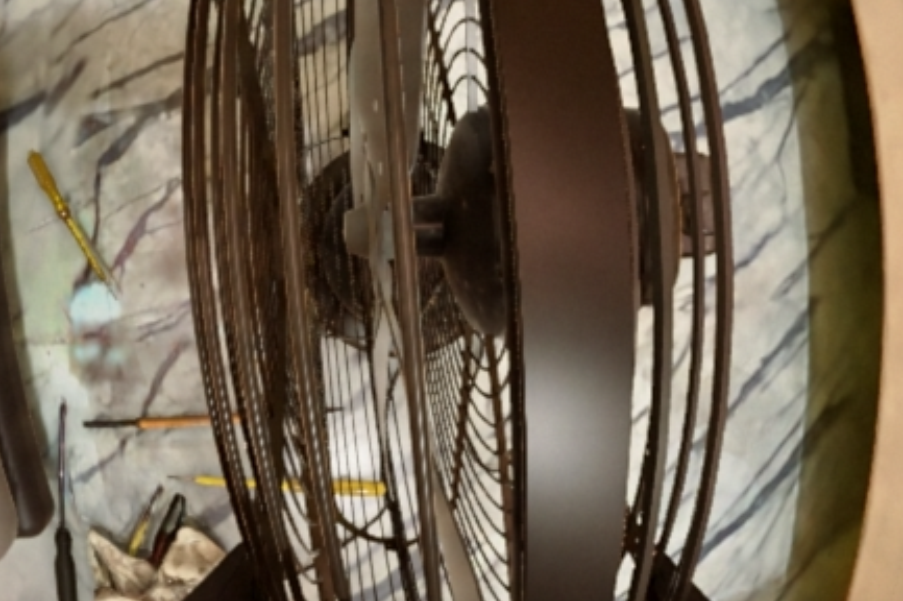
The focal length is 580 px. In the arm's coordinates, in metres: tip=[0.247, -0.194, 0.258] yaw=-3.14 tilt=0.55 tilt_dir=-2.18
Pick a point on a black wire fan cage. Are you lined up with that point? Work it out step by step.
Black wire fan cage: pixel (282, 393)
Spot straight below the gripper: (315, 357)
Error right in the image ≈ -0.030 m
Error up in the image ≈ 0.025 m (as if seen from straight overhead; perspective puts the point's pixel below the landing spot)
Image right, in the arm's axes = (cos(yaw), sin(yaw)) = (cos(-3.14), sin(-3.14)) = (-1.000, -0.002)
Image up, in the arm's axes = (-sin(yaw), cos(yaw)) = (0.002, -1.000)
Move = error right × image right + error up × image up = -0.030 × (-1.000, -0.002) + 0.025 × (0.002, -1.000) = (0.030, -0.025) m
New position = tip + move = (0.247, -0.194) + (0.030, -0.025) = (0.277, -0.219) m
Length of the move = √(0.030² + (-0.025)²) = 0.039 m
Lined up (within 0.02 m)? 0.039 ≥ 0.02, so no
